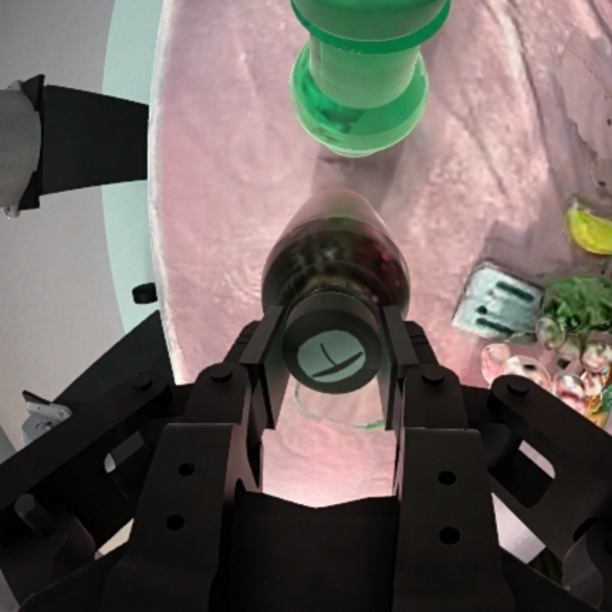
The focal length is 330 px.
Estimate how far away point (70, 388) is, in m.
0.445
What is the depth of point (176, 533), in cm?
2.7
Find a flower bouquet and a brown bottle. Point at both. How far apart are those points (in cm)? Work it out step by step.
Flower bouquet: at (572, 315), depth ≈ 25.1 cm
Brown bottle: at (306, 263), depth ≈ 10.8 cm
Offset in the image plane ≈ 22.6 cm
Depth offset = 25.1 - 10.8 = 14.3 cm
Distance = sqrt(offset in the image plane^2 + depth offset^2) = sqrt(22.6^2 + 14.3^2) = 26.7 cm
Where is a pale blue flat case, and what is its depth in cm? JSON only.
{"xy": [487, 311], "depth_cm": 28.4}
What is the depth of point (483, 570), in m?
0.024
